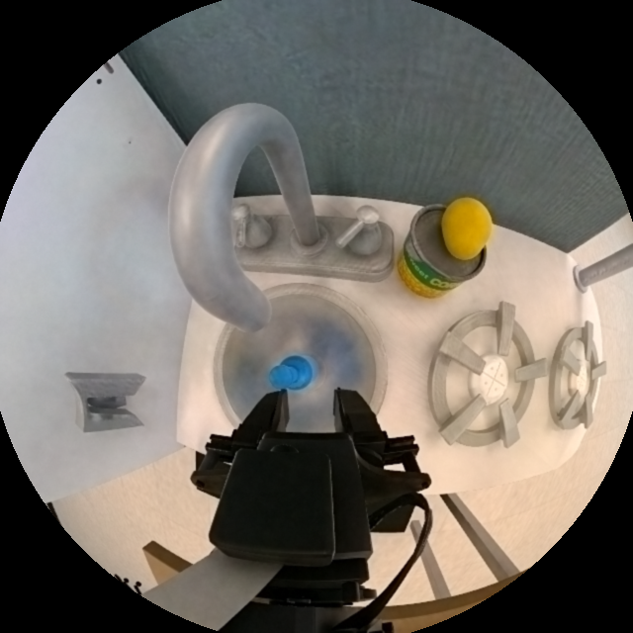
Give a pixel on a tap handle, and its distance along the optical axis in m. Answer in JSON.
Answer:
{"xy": [360, 240], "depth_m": 0.168}

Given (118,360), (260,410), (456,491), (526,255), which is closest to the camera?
(260,410)

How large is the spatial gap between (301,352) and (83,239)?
0.233 meters

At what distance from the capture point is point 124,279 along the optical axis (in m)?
0.128

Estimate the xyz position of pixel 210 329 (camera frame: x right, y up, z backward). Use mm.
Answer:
(-107, -13, -212)

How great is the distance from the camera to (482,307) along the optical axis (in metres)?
0.182

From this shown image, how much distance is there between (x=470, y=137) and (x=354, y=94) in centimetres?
9.4

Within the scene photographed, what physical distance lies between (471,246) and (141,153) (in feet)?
0.810

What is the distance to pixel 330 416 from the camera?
0.217 m

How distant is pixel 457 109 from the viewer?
8.8cm

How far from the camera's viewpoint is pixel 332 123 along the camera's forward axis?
13.1cm

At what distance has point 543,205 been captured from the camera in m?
0.130

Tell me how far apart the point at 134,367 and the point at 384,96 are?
0.922ft

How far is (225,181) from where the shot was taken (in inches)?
1.95

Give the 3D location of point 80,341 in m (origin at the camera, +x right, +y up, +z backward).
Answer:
(-0.158, -0.017, -0.093)

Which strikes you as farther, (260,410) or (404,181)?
(404,181)

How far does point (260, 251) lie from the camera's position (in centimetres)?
20.3

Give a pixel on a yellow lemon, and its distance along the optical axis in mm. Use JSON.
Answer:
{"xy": [464, 242], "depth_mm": 112}

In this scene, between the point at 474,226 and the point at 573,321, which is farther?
the point at 573,321

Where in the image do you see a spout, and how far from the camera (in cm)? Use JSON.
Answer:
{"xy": [219, 287], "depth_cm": 6.3}
